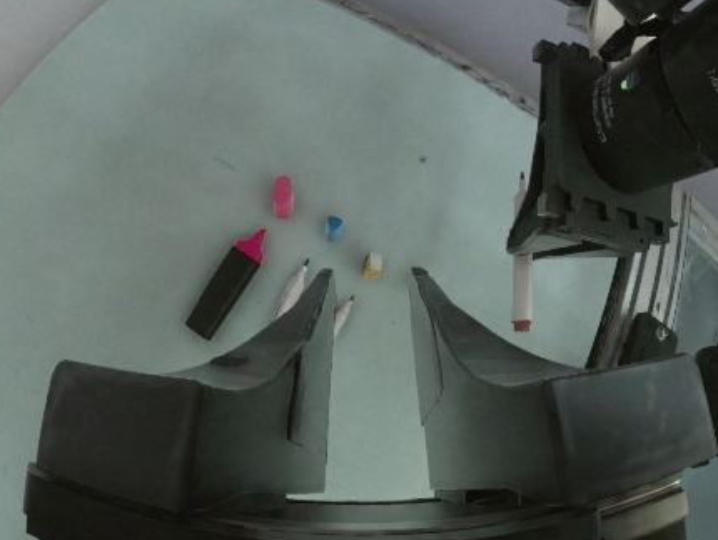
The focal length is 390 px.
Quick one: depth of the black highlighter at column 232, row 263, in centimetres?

29.6 cm.

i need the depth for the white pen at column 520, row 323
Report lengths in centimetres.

22.1 cm.

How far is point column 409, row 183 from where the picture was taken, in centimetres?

34.9 cm.

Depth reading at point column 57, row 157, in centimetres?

30.6 cm.

